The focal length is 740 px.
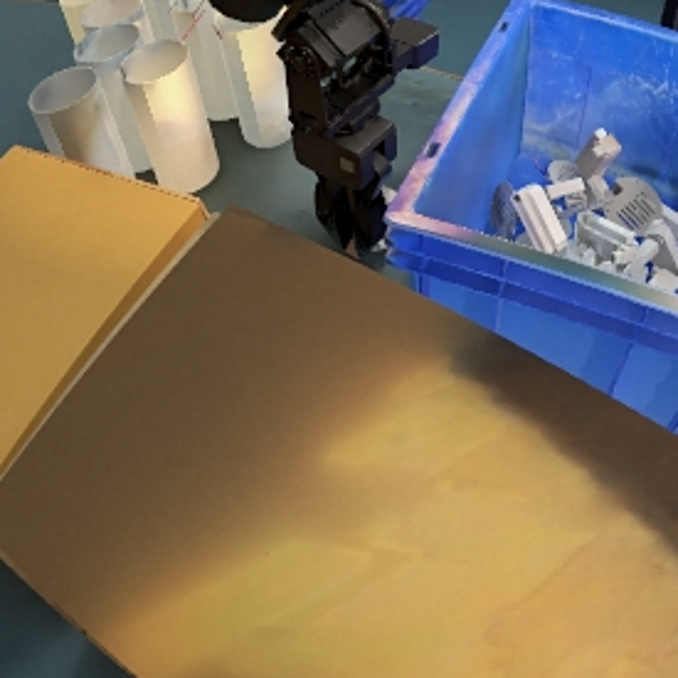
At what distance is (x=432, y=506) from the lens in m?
0.302

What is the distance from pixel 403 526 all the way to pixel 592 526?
0.081 m

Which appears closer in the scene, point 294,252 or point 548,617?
point 548,617

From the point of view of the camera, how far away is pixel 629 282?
50.5 centimetres

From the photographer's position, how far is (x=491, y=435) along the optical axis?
31.9 cm

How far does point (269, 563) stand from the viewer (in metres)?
0.291

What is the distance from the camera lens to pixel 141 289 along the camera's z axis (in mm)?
529

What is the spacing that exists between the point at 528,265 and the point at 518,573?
0.288 metres

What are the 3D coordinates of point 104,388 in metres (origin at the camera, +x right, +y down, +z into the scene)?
(-0.115, 0.023, 0.351)

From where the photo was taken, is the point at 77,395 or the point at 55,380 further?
the point at 55,380

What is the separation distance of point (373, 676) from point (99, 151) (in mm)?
727

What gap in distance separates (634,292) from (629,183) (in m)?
0.349

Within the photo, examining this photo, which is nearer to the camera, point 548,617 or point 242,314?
point 548,617

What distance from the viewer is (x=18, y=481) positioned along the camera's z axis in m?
0.325

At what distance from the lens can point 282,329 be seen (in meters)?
0.362

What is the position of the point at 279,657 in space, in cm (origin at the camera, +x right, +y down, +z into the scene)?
(-2.3, 12.2, 26.8)

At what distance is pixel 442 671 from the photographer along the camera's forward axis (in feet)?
0.854
